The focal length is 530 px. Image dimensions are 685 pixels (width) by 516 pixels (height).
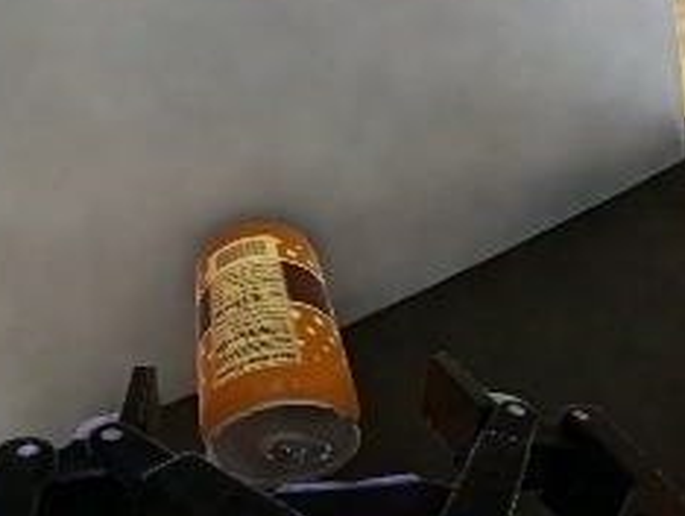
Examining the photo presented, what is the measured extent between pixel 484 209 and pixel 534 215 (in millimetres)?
32

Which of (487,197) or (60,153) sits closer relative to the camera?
(60,153)

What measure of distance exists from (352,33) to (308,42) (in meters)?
0.017

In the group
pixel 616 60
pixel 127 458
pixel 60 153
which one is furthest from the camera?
pixel 616 60

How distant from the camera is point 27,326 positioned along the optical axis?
9.34 inches

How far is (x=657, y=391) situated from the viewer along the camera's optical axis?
7.60 inches

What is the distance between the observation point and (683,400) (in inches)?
7.30

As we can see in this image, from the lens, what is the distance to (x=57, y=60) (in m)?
0.169

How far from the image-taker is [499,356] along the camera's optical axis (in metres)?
0.237

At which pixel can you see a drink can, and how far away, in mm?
[267,300], 188 mm

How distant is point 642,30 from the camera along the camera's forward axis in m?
0.217

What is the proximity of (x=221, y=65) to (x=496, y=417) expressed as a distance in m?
0.153

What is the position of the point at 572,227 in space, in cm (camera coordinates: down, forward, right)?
(-1.9, 27.1, 12.6)

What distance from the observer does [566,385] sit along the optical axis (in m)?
0.213

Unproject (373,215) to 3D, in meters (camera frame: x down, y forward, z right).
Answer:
(-0.020, 0.247, 0.015)

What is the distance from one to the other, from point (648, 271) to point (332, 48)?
17.7cm

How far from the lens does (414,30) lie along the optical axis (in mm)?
199

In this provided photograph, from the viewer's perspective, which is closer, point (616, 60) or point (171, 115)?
point (171, 115)
